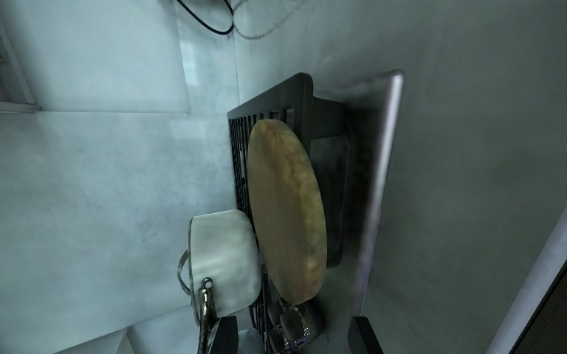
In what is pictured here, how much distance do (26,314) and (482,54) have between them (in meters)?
1.068

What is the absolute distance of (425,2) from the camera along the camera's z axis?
8.4 centimetres

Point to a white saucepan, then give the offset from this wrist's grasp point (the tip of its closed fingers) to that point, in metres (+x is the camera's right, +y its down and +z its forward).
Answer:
(220, 292), offset (-0.106, 0.110, 0.183)

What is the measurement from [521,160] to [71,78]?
0.770 m

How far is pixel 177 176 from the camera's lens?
0.566 meters

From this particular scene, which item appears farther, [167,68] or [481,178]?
[167,68]

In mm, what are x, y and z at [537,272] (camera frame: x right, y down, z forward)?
(95, 36, 64)

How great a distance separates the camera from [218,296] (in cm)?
27.2

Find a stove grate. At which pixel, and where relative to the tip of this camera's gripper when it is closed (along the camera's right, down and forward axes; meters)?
(331, 115), offset (0.031, -0.121, 0.038)

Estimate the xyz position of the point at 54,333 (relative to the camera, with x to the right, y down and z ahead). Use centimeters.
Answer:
(-74.7, 51.1, 55.3)

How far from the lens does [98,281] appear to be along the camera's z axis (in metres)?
0.561

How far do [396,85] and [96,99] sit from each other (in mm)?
696

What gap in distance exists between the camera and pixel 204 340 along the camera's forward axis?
22.6 cm

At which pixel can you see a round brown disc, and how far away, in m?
(274, 182), 0.142 m

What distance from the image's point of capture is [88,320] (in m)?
0.582

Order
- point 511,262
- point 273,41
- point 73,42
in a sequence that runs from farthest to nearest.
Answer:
1. point 73,42
2. point 273,41
3. point 511,262

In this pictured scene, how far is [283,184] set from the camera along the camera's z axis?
0.406ft

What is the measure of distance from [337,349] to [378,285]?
11.6cm

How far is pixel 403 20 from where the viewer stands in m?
0.094

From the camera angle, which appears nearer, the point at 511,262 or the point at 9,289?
the point at 511,262
